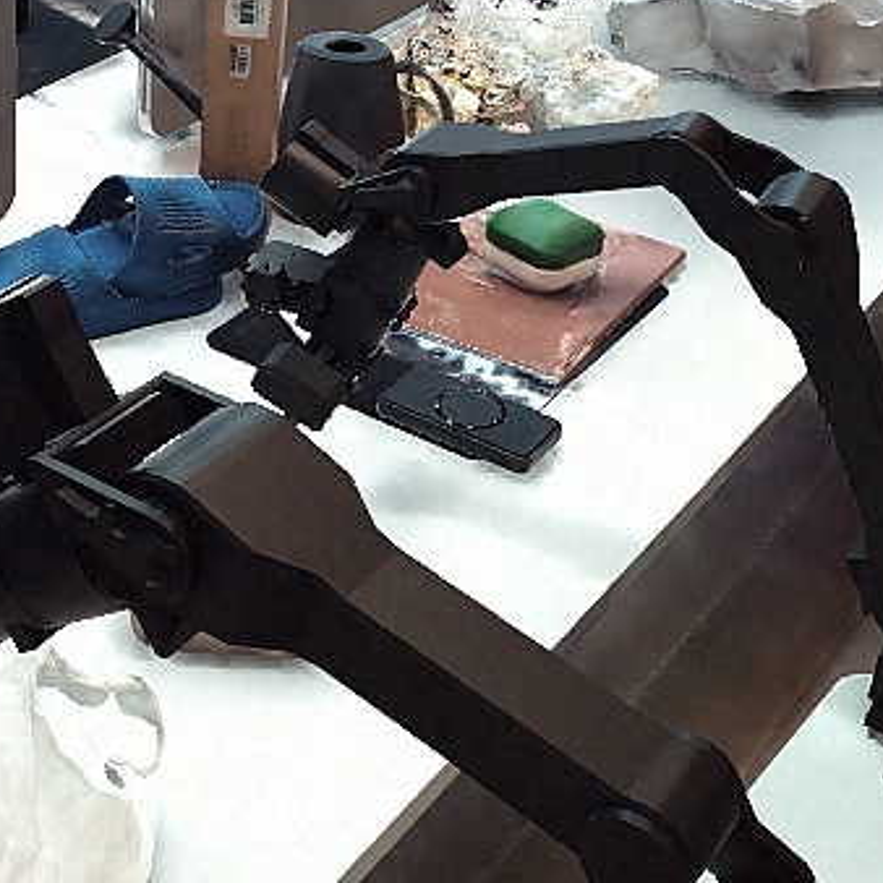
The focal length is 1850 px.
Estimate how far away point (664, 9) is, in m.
2.21
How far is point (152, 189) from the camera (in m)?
1.64
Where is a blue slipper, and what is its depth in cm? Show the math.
Location: (116, 233)
Endpoints: (165, 177), (165, 295)
Size in the image = 295 - 177 = 118 px
Physical size ≈ 10.7 cm
Distance from the camera = focal length · physical size / size in the image = 1850 · 10.7 / 118 = 167.8 cm
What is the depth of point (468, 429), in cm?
150.1
